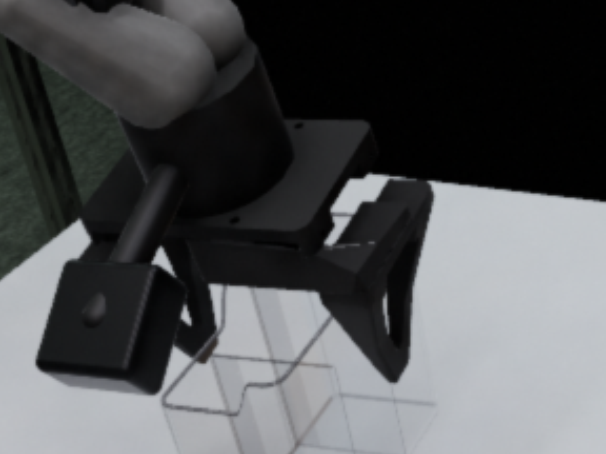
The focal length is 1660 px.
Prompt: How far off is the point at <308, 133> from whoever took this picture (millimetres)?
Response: 633mm

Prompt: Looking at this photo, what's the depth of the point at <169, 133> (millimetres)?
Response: 587mm

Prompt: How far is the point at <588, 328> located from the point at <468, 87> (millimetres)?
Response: 1275mm

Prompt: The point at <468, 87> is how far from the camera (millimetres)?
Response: 2040mm

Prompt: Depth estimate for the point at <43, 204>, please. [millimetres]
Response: 2207mm

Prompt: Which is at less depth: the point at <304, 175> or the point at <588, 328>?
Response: the point at <304, 175>

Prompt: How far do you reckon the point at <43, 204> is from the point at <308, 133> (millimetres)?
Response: 1612mm

